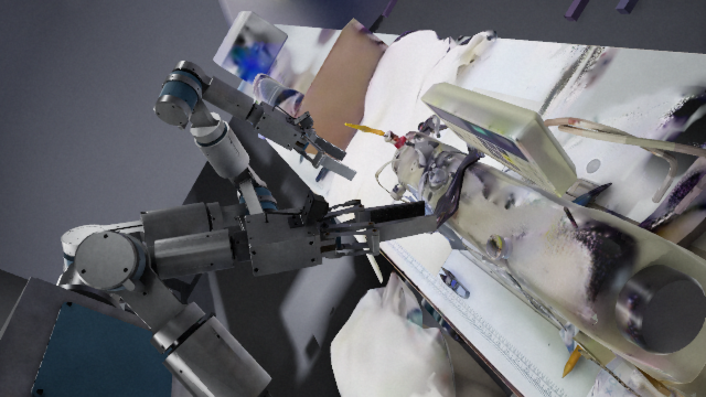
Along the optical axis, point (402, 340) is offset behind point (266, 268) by 1.147 m.
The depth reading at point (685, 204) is 0.516 m.
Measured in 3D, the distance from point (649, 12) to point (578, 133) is 1.879 m.
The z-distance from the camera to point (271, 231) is 0.692 m.
